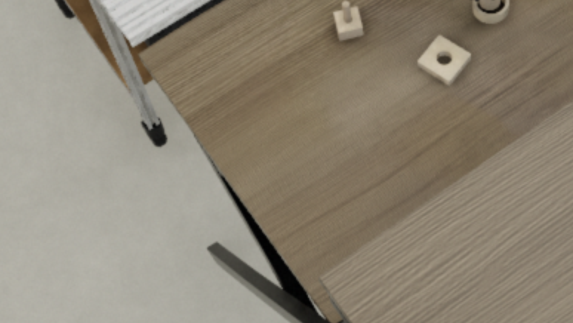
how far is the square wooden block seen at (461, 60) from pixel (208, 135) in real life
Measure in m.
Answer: Approx. 0.30 m.
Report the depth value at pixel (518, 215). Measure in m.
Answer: Approx. 1.26 m.
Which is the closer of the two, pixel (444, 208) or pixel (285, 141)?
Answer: Pixel (444, 208).
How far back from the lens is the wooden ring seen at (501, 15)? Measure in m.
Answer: Approx. 1.49 m.
